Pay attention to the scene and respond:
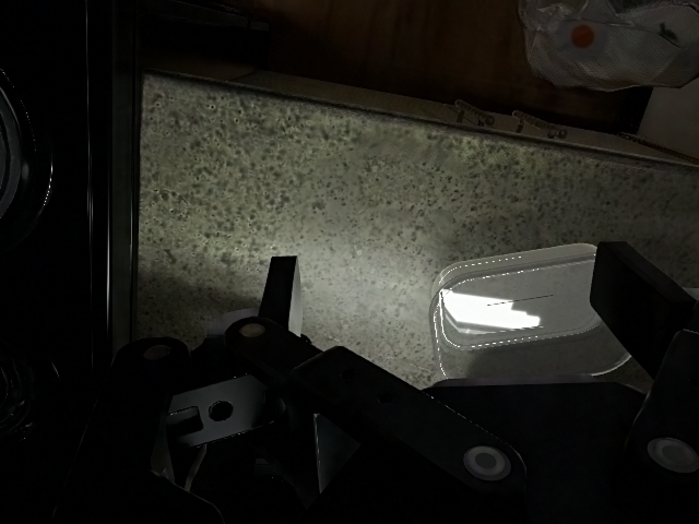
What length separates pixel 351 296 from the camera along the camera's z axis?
0.572 m

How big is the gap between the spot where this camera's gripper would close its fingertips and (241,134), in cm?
37.9

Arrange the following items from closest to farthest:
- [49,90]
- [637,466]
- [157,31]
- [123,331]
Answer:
1. [637,466]
2. [49,90]
3. [157,31]
4. [123,331]

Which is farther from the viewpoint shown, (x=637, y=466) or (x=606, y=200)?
(x=606, y=200)

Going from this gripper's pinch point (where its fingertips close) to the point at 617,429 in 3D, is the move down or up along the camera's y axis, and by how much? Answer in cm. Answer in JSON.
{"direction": "down", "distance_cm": 2.8}

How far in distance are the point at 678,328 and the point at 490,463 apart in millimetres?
76

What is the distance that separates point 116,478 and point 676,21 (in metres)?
1.088

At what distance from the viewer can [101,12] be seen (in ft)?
1.343

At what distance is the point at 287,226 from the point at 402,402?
1.533ft

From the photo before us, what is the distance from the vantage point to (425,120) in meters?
0.508

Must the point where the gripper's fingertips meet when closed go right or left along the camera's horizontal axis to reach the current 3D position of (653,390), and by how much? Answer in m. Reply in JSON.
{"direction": "right", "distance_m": 0.020}

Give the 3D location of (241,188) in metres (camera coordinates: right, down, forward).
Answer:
(-0.104, -0.071, 0.528)

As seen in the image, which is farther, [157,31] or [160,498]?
[157,31]

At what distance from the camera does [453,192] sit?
53.1 centimetres

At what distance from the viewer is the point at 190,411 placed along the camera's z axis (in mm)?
111

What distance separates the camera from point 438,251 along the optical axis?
554 millimetres

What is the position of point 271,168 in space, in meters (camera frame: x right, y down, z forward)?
(-0.075, -0.089, 0.521)

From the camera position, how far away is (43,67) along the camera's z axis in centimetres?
43.5

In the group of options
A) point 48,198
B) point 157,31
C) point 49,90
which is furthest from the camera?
point 157,31

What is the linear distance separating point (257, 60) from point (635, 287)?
1.106m

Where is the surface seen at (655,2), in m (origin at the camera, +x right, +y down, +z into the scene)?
(0.529, -0.448, 0.942)

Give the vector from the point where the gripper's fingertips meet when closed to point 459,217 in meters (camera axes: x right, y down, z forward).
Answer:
(0.081, -0.043, 0.368)

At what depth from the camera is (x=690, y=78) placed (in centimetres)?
94.7

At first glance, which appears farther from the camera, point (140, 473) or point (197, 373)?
point (197, 373)

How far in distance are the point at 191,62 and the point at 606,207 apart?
48.7 centimetres

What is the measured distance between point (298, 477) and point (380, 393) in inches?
1.23

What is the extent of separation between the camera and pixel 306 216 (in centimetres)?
53.9
